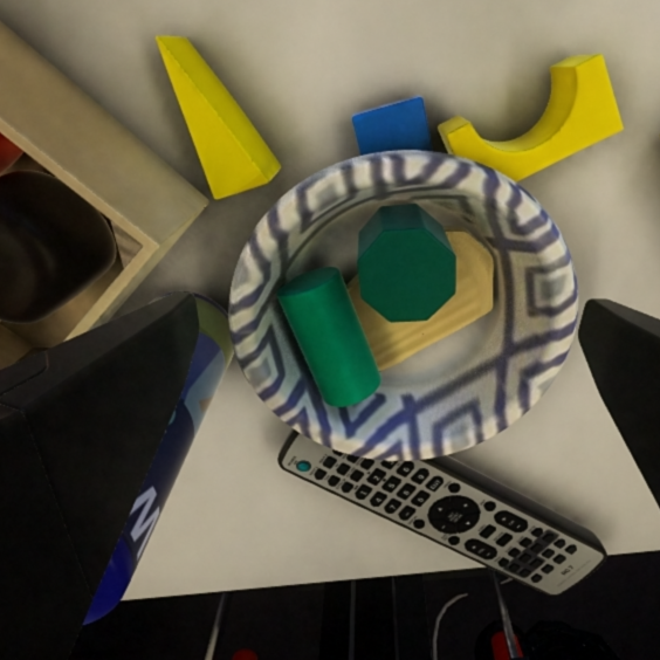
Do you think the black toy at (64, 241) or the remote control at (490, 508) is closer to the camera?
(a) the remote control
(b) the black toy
(b)
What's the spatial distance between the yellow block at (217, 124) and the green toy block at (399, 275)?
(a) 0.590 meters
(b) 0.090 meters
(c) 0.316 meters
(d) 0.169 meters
(b)
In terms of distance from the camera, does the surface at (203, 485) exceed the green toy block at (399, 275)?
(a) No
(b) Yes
(b)
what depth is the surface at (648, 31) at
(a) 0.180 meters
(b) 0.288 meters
(a)
